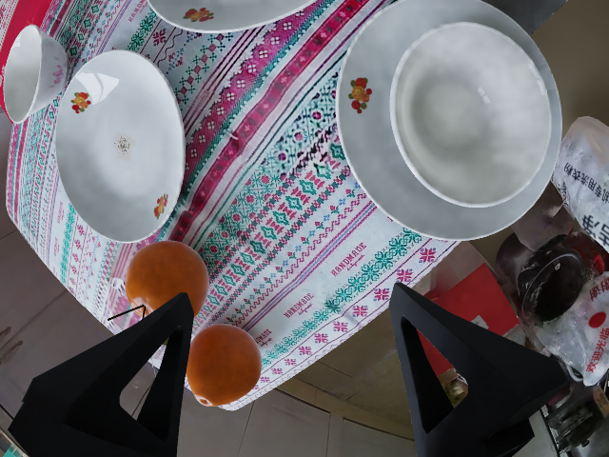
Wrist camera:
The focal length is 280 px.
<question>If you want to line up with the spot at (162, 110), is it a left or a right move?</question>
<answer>left</answer>
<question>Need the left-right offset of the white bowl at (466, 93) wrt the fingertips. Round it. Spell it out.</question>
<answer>right: thirteen centimetres</answer>
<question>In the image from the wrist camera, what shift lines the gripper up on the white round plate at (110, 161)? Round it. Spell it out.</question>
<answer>left: eighteen centimetres, then up: three centimetres</answer>
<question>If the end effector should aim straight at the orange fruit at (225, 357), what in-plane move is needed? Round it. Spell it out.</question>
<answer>left: six centimetres, then down: thirteen centimetres</answer>
